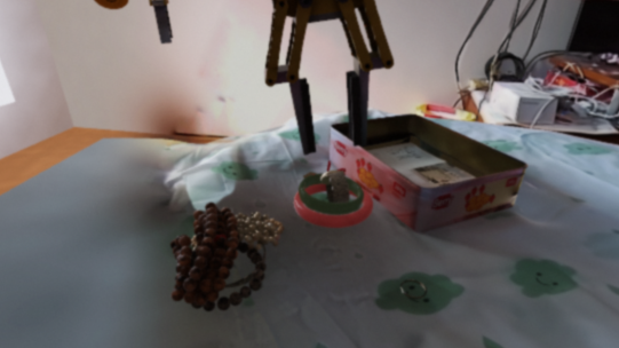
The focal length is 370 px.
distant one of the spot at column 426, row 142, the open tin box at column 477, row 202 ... spot at column 426, row 142
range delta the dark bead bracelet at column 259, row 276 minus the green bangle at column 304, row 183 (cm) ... -11.7
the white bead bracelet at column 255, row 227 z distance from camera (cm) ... 32.1
